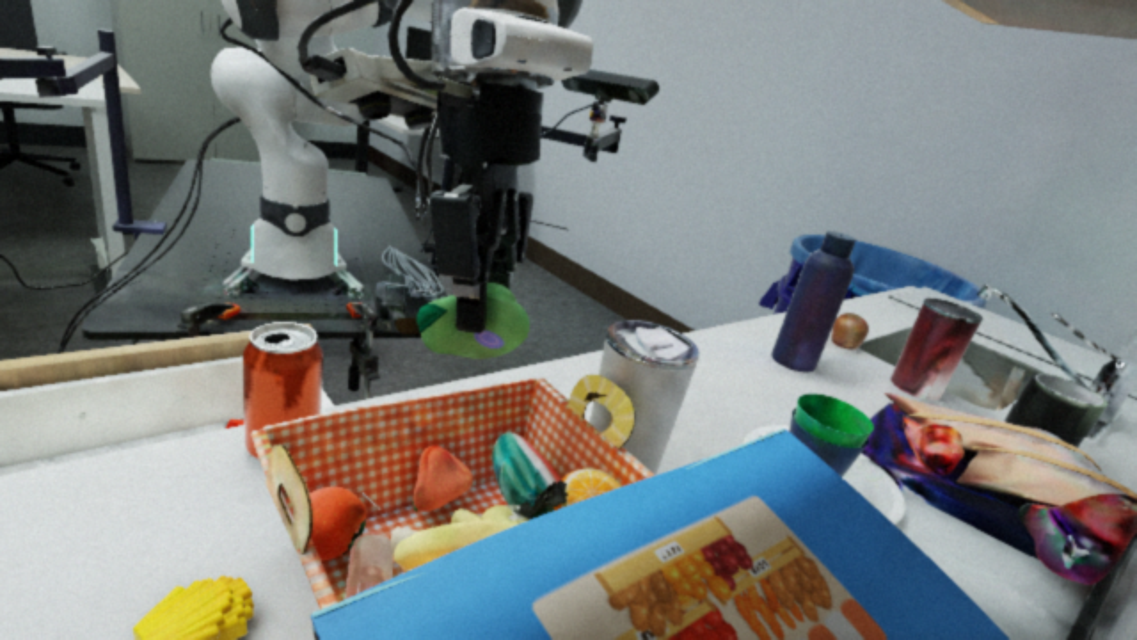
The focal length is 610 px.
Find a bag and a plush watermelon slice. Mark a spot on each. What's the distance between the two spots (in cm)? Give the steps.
Bag: at (1068, 532), depth ≈ 61.2 cm
Plush watermelon slice: at (523, 484), depth ≈ 52.9 cm
Difference in the image plane ≈ 54.3 cm
Depth difference = 61.2 - 52.9 = 8.3 cm
Total distance = √(difference in the image plane² + depth difference²) = √(54.3² + 8.3²) = 54.9 cm
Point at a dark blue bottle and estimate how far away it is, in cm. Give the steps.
Position in the image: (802, 344)
Edges: (789, 369), (834, 256)
Span in the image = √((834 - 789)² + (369 - 256)²) = 122 px
Actual span ≈ 19.1 cm
Depth = focal length × actual span / span in the image = 610 × 19.1 / 122 = 95.5 cm
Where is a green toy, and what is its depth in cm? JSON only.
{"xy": [437, 320], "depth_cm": 46.5}
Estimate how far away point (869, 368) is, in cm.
105.1
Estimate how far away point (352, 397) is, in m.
2.196
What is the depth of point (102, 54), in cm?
115.3
